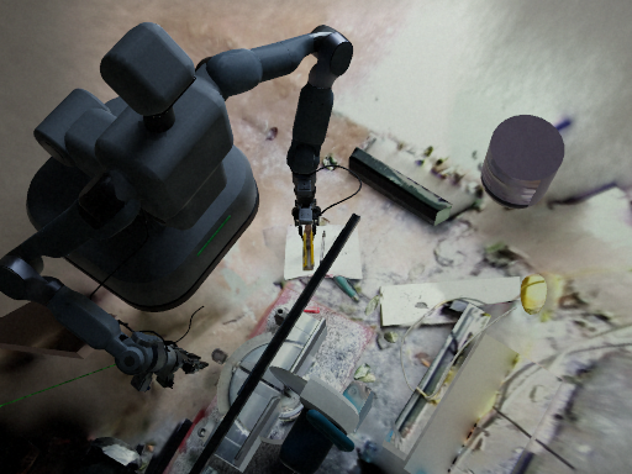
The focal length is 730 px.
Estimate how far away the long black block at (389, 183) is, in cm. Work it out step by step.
Physical span ≈ 38.1 cm
Edges: (348, 158), (447, 218)
Span in pixels = √((447 − 348)² + (218 − 158)²) = 116 px
Distance = focal length × physical span / span in pixels = 730 × 38.1 / 116 = 239.8 cm
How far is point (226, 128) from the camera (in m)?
1.800
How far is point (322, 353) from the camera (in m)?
2.248
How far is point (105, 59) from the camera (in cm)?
144.5
